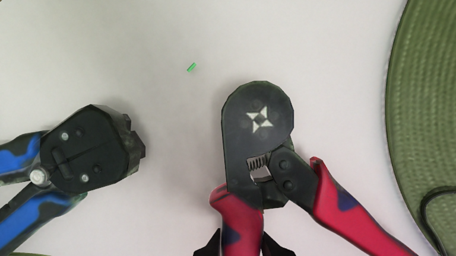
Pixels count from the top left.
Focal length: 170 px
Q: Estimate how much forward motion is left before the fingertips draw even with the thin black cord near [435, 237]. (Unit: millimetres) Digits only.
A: 11
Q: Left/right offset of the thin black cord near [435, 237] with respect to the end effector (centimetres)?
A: right: 15.3
